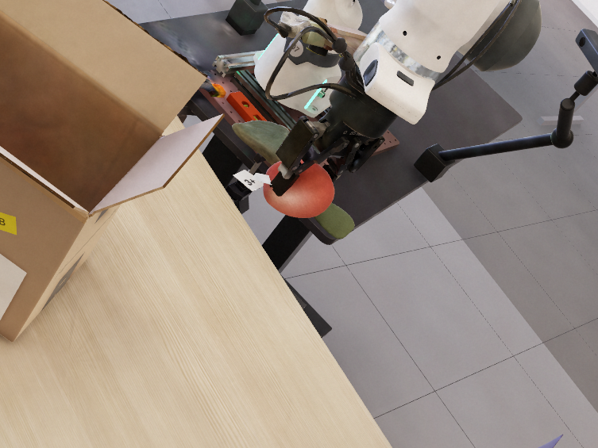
Range to the plush toy at pixel [305, 199]? Report lengths in mm. Write numbers in words. Nine hundred ninety-one millimetres.
Need the closer of the spot at pixel [401, 160] and the cardboard box at pixel [5, 213] to the camera. The cardboard box at pixel [5, 213].
How far from the camera would you say the spot at pixel [55, 427] is? Report lengths in mm. Write numbers in words. One thousand eighty-nine millimetres.
Out of the spot at pixel [29, 65] and the spot at pixel [331, 184], which one is the farther away? The spot at pixel [29, 65].
How far is the spot at pixel [401, 160] from the cardboard box at pixel [5, 213]? Report lengths in mm. Write numbers in words. One thousand one hundred thirty-eight millimetres.
Estimate depth: the spot at pixel [94, 25]. Report lengths in mm. Write numbers in words. One thousand one hundred sixty-three millimetres.
Say the depth of the spot at pixel [52, 366]. Report lengths in mm. Write numbers in words. One thousand one hundred forty-seven millimetres.
What distance separates the spot at pixel [3, 266] from the camera? Report lengths in mm. Write numbers in words. One thousand sixty-nine millimetres.
